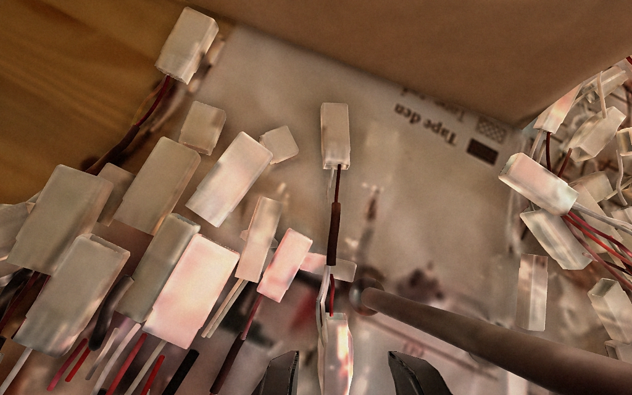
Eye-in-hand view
Q: Work out whether the surface at (486, 357) or the surface at (211, 0) is the more distant one.
A: the surface at (211, 0)
Q: Work out whether the surface at (152, 192) or the surface at (497, 34) is the more distant one.
A: the surface at (497, 34)
Q: So how far away from us is the surface at (189, 74) in this picture (meters)? Roughly is fine.
A: 0.13 m
Q: I need to know if the surface at (539, 89) is closer than 0.09 m to the camera.
A: no
